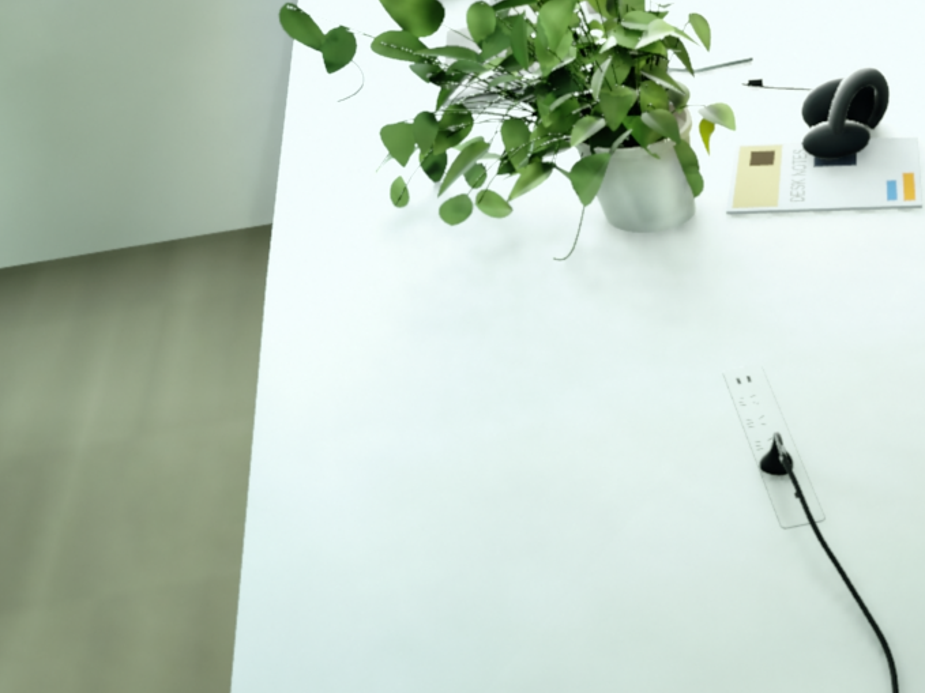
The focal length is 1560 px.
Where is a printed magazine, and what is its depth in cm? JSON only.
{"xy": [801, 184], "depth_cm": 211.1}
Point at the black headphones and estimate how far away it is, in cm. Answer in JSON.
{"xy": [845, 102], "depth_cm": 212.5}
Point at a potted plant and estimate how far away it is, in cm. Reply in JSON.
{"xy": [642, 117], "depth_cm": 194.4}
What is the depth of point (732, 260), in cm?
198.4
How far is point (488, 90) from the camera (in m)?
2.029
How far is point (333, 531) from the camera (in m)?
1.637
